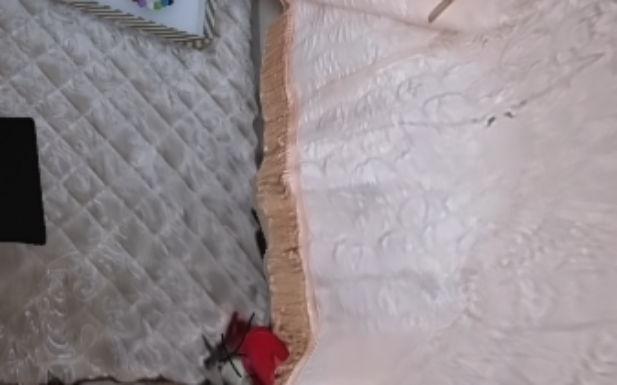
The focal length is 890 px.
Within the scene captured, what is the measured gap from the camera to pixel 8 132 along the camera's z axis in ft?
2.754

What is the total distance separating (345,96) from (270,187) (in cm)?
12.5

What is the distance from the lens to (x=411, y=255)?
0.851m

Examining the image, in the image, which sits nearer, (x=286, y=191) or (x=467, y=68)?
(x=467, y=68)

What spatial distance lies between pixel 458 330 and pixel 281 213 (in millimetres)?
233

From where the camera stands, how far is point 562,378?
727mm

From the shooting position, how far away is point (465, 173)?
0.830m

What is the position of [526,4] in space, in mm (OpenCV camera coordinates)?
(201, -173, 809)

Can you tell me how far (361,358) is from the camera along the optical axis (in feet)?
2.859

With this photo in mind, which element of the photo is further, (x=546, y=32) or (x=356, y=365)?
(x=356, y=365)

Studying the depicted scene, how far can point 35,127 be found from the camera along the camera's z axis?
858 millimetres

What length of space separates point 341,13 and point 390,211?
0.736 feet

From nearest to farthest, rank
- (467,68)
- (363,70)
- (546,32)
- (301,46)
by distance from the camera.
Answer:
(546,32)
(467,68)
(363,70)
(301,46)

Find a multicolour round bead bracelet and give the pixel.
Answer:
[140,0]

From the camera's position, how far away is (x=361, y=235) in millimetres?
887

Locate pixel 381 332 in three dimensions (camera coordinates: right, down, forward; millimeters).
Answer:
(71, 135, 866)

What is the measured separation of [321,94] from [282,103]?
57mm

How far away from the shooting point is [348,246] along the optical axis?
0.892m
